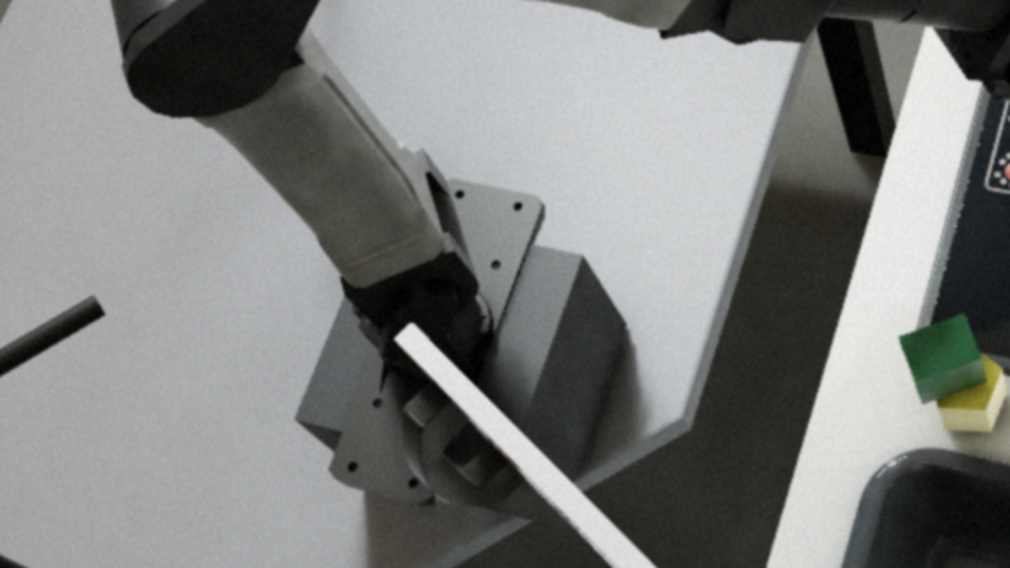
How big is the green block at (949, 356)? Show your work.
Actual size ~ 3.6 cm
Edges: (910, 370), (977, 347)
Size in pixels = sqrt((977 - 910)**2 + (370 - 347)**2) = 71 px
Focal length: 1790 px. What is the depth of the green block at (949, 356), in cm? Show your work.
Depth = focal length * actual size / size in pixels = 1790 * 3.6 / 71 = 90.8 cm
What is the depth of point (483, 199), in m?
1.102
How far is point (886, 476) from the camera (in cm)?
96.5
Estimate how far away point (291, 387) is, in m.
1.208
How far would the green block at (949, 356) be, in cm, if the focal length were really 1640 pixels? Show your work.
Depth = focal length * actual size / size in pixels = 1640 * 3.6 / 71 = 83.2 cm
